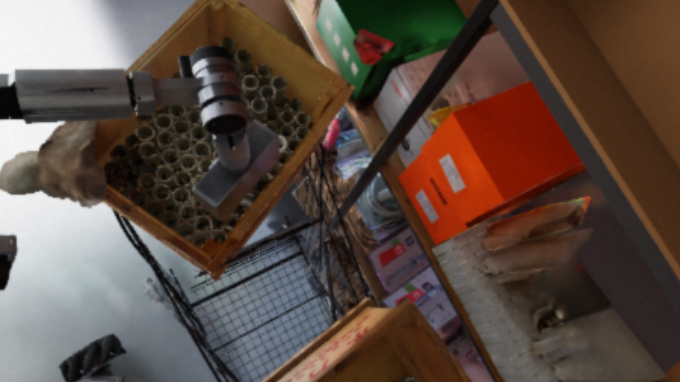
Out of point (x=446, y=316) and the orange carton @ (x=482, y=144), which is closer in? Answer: The orange carton @ (x=482, y=144), I think.
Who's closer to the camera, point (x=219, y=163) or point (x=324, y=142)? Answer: Pretty sure it's point (x=219, y=163).
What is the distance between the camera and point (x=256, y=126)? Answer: Its depth is about 67.7 cm.
